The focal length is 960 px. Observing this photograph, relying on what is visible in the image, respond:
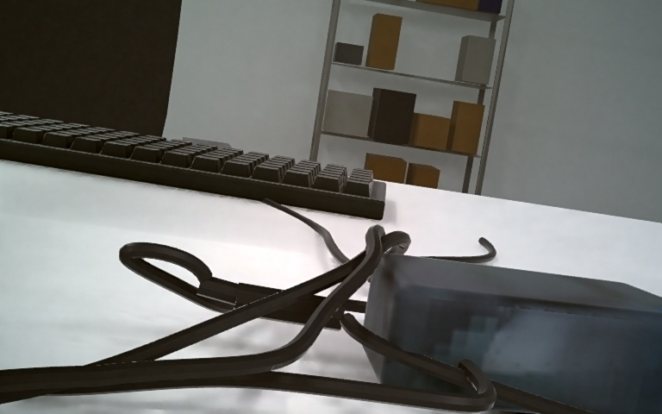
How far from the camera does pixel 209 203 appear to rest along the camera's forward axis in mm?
546

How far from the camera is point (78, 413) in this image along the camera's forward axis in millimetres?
203

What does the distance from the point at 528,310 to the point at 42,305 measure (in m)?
0.140

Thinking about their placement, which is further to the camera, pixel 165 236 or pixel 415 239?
pixel 415 239

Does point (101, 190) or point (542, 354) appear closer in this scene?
point (542, 354)

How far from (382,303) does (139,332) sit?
0.069m

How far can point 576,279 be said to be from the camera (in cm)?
28.8

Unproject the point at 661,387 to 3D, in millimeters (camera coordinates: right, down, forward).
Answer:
(87, 47, 252)

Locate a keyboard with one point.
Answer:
(149, 159)

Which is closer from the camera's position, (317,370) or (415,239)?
(317,370)

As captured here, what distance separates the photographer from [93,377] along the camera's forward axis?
17.6 cm

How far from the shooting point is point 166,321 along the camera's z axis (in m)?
0.285

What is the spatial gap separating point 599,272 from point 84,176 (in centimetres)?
30.4

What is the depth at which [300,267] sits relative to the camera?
399mm

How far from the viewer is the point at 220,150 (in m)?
0.667

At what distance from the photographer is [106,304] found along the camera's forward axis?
29.3 cm

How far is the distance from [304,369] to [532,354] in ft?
0.199

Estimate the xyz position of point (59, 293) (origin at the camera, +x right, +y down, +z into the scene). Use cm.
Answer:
(-8.4, 2.7, 29.8)
